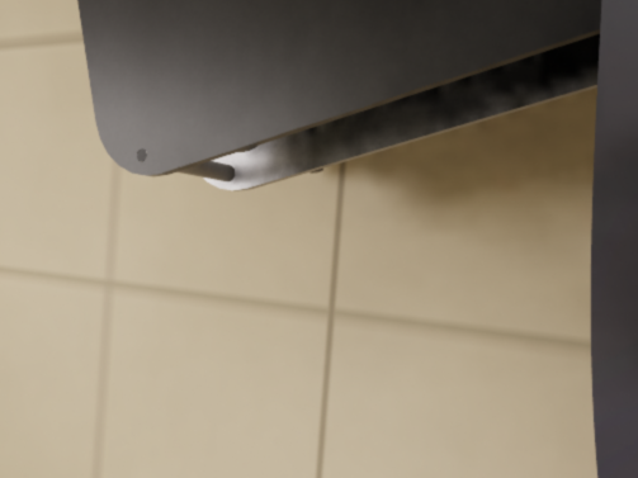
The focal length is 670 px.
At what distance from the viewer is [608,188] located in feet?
0.708

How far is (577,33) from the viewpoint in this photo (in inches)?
19.17

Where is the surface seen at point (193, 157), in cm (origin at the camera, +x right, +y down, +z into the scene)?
(-11.9, -7.7, 64.2)

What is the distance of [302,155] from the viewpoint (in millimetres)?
756

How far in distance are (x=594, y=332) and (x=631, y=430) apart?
0.106 feet

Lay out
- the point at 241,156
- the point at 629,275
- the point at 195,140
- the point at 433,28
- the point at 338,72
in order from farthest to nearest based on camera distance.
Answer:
1. the point at 241,156
2. the point at 195,140
3. the point at 338,72
4. the point at 433,28
5. the point at 629,275

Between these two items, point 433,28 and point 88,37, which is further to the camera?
point 88,37

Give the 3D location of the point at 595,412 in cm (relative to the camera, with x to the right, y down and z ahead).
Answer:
(9.0, 5.6, 21.5)

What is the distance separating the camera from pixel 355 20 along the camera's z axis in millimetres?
569

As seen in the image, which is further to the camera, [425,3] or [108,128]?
[108,128]

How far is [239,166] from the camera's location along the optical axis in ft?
2.607

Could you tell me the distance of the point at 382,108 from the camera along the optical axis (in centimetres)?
71.4

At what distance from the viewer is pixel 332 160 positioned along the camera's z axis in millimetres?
738

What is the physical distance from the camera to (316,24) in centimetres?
58.6

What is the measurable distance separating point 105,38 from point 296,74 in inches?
9.10

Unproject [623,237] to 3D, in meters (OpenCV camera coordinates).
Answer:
(0.097, 0.000, 0.213)

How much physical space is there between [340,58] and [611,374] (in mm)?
418

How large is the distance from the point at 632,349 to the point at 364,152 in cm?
52.8

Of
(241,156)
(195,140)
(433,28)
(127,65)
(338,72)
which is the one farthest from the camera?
(241,156)

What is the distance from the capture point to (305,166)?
2.474ft

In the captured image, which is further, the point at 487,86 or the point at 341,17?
the point at 487,86

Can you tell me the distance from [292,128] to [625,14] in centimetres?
39.8

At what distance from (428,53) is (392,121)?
0.561 feet
